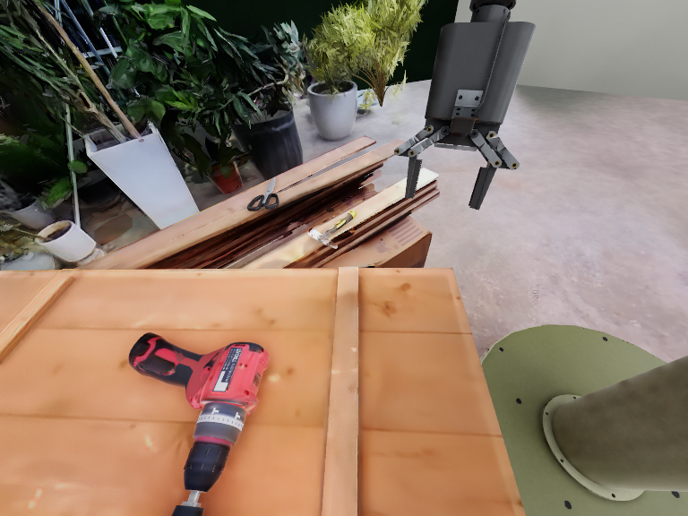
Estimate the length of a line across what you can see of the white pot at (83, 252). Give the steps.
Real size ~ 19.7 cm
Opposite edges: (61, 258), (79, 227)
Apparent size = sqrt((79 - 61)**2 + (258 - 227)**2) = 36 px
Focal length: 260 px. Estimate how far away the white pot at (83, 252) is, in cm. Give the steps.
Depth = focal length * real size / apparent size = 260 * 19.7 / 36 = 142.3 cm
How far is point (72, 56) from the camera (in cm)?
123.8
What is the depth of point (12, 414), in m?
0.345
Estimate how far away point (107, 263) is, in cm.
59.8
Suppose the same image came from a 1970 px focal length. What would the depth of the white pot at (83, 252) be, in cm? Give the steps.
Depth = focal length * real size / apparent size = 1970 * 19.7 / 36 = 1078.0 cm
